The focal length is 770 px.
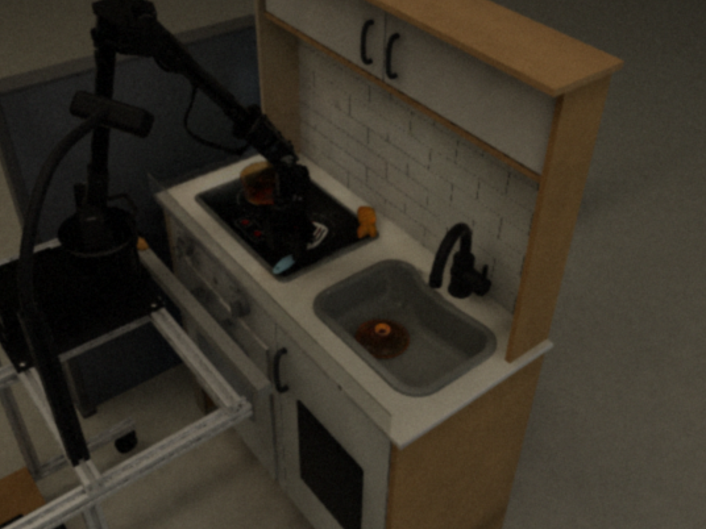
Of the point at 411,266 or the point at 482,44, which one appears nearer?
the point at 482,44

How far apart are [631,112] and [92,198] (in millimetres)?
2173

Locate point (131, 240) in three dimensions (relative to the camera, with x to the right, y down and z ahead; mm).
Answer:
(-297, -33, 1053)

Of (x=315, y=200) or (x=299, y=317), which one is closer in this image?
(x=299, y=317)

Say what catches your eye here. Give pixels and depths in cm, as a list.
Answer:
- amber pot lid [381,330]: 117.2 cm
- door [352,503]: 115.9 cm

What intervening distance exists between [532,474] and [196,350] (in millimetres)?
825

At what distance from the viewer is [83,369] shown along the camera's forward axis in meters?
1.588

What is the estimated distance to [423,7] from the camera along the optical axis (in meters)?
0.905

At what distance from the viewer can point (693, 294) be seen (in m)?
1.956

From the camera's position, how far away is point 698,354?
179.6cm

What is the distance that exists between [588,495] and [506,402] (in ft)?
1.716

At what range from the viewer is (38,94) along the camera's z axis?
122.2cm

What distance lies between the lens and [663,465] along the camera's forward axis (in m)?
1.563

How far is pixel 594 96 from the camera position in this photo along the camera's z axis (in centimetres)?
82.8

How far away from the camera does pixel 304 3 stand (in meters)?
1.131

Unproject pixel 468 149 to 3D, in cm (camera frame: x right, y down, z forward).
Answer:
(16.0, -16.0, 106.3)

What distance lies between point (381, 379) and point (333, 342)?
92 mm

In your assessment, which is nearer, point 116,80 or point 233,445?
point 116,80
